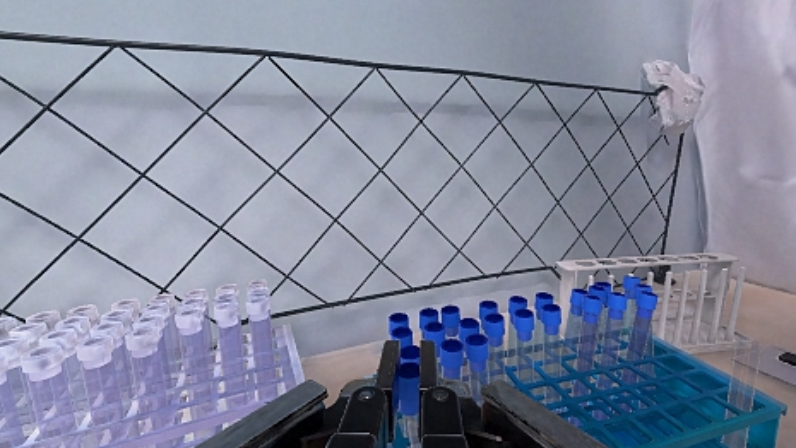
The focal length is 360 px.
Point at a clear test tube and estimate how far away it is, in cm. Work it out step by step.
Position in the image: (745, 402)
Edge pixels: (738, 408), (749, 338)
Size in the image = √((749 − 738)² + (408 − 338)²) = 71 px
True size ≈ 4.4 cm
Distance = focal length × true size / size in the image = 360 × 4.4 / 71 = 22.3 cm
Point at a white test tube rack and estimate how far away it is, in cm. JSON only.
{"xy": [683, 329], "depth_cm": 44.0}
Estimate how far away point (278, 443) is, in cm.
9.9
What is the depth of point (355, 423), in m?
0.102
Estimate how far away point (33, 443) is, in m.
0.201
